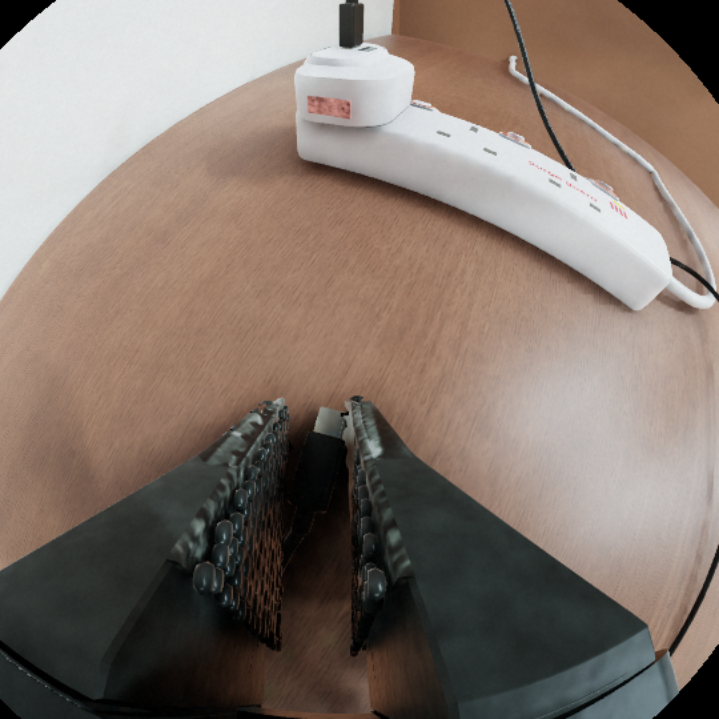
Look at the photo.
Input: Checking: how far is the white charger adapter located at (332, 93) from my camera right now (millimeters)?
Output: 99 millimeters
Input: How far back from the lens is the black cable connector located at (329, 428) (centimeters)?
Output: 8.8 centimeters
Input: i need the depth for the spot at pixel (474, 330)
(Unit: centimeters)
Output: 11.0 centimeters
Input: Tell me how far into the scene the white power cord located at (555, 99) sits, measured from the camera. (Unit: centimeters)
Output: 24.8 centimeters
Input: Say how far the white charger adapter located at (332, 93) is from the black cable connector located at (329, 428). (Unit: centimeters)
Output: 12.8 centimeters
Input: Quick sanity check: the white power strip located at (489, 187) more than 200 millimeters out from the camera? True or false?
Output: False
